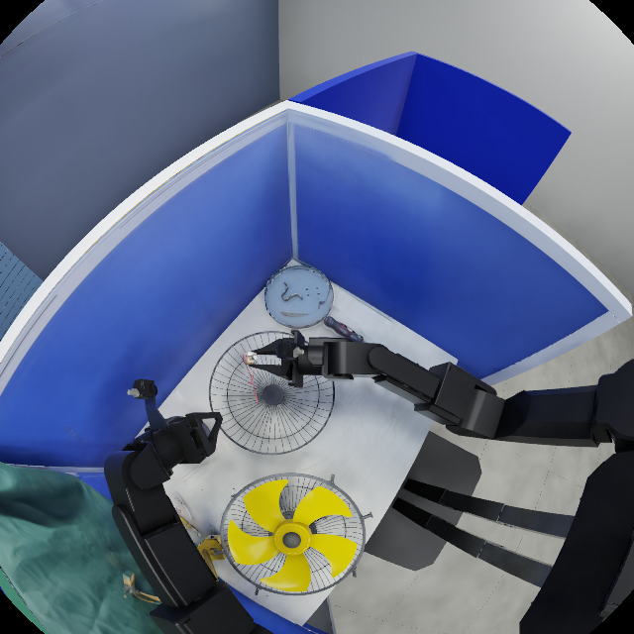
Operator: I want the one farther from the camera, the spot at pixel (488, 111) or the yellow fan blade near (296, 565).
Robot: the spot at pixel (488, 111)
Operator: Am I right that the spot at pixel (530, 480) is closer to the camera than the light blue disc near (308, 285), or not? Answer yes or no.
Robot: no
Operator: Figure out whether the spot at pixel (311, 211) or the spot at pixel (484, 219) is nearer the camera.
Robot: the spot at pixel (484, 219)
Operator: Is the spot at pixel (345, 456) more in the foreground than the spot at pixel (366, 115)? Answer yes or no.
Robot: yes
Operator: What's the camera depth reading for the spot at pixel (102, 553)? Measure in cm.
Robot: 26.2 cm
Operator: Please determine how far apart the yellow fan blade near (296, 565) and the light blue disc near (308, 285) are. Measure in cm.
Robot: 71.7 cm
